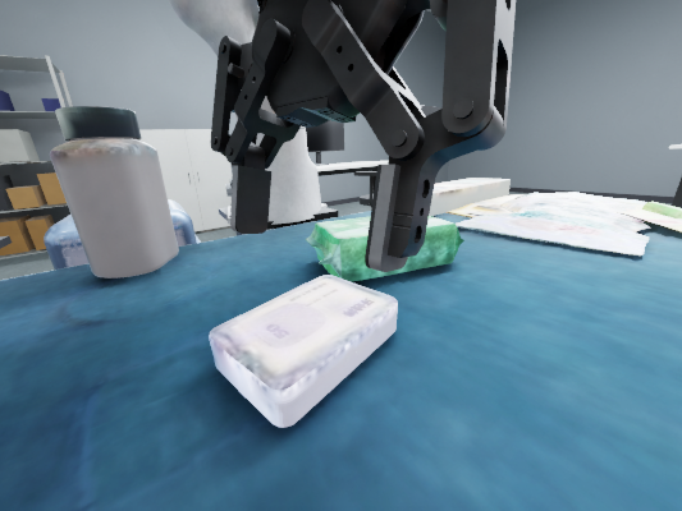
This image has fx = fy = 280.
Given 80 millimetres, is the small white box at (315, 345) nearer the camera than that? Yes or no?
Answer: no
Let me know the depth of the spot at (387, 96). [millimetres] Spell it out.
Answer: ninety-four millimetres
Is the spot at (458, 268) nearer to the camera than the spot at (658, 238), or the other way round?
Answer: the spot at (458, 268)
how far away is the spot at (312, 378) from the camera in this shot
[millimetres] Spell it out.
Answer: one hundred fifteen millimetres
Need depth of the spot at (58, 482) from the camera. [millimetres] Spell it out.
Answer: ninety-one millimetres
